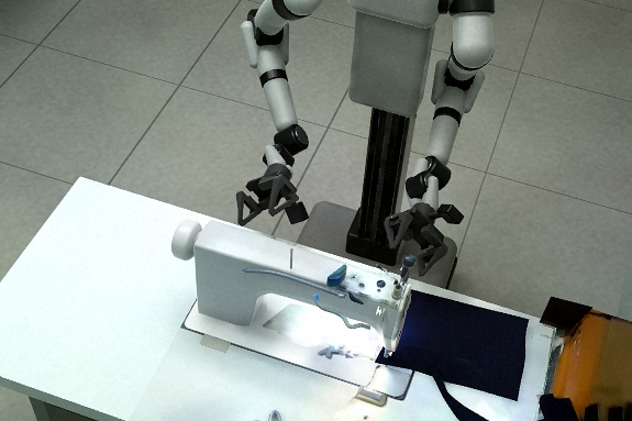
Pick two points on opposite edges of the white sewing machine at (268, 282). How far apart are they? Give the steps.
Physical span ≈ 42.9 cm
Edge pixels: (194, 265), (405, 315)
Span in the image = √((405 − 194)² + (315 − 265)²) = 217 px
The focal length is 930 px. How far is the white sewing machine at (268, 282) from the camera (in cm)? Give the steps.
Depth = focal length × physical span / span in the image = 930 × 42.9 / 217 = 183.9 cm
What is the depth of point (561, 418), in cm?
184.1
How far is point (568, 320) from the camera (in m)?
2.001
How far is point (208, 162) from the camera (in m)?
3.284
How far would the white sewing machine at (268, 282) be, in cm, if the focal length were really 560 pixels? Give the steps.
Depth = focal length × physical span / span in the image = 560 × 42.9 / 217 = 110.7 cm
